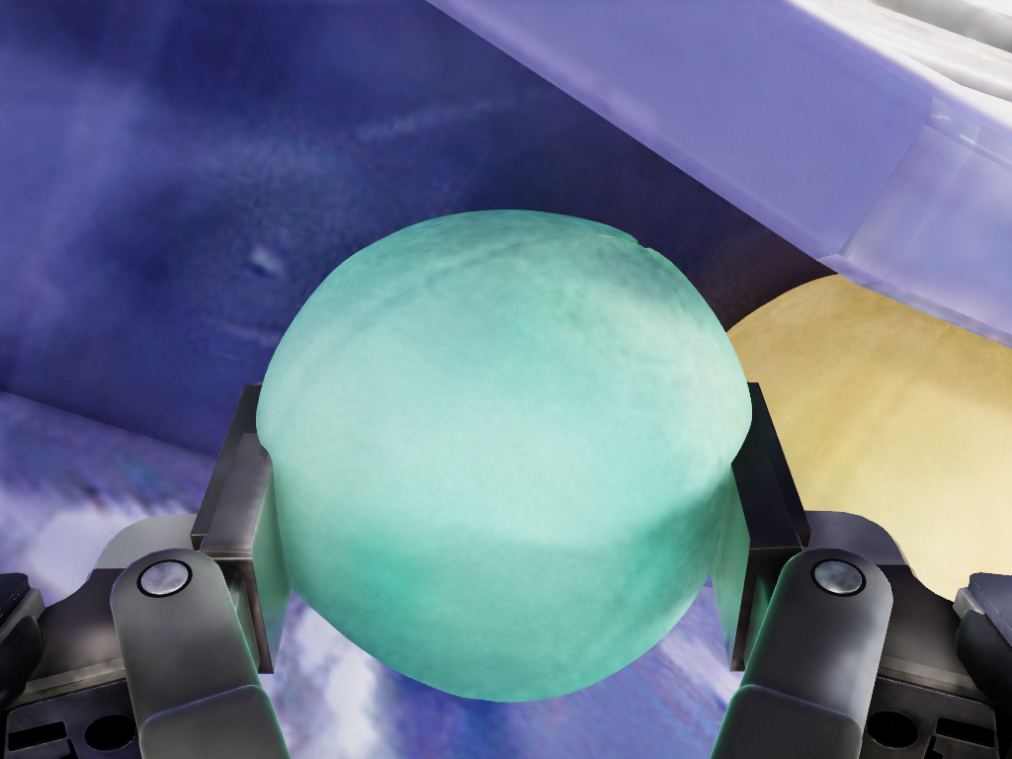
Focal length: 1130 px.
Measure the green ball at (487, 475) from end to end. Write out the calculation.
Actual size ≈ 6.3 cm
Edges: (432, 687), (556, 213)
Size in the image = sqrt((556 - 432)^2 + (687 - 213)^2) = 490 px
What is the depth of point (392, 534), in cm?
13.3
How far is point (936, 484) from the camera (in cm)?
17.4
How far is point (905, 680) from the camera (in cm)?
11.8
